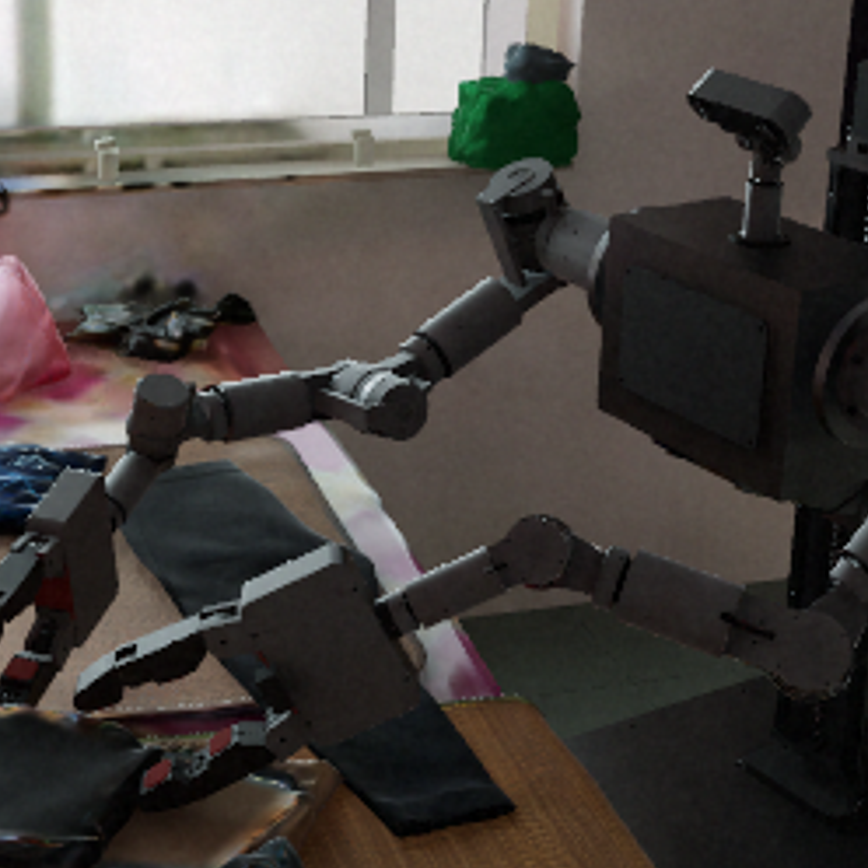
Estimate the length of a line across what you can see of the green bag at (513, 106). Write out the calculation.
Actual size ≈ 20.9 cm
Endpoints: (455, 106), (576, 106)
Size in the image = 576 - 455 = 121 px
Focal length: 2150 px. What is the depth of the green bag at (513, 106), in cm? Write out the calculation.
Depth = focal length · actual size / size in the image = 2150 · 20.9 / 121 = 371.4 cm
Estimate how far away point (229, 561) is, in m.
2.727
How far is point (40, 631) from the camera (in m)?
2.399
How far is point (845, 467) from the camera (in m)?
2.349
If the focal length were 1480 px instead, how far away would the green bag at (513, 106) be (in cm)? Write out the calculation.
Depth = focal length · actual size / size in the image = 1480 · 20.9 / 121 = 255.6 cm
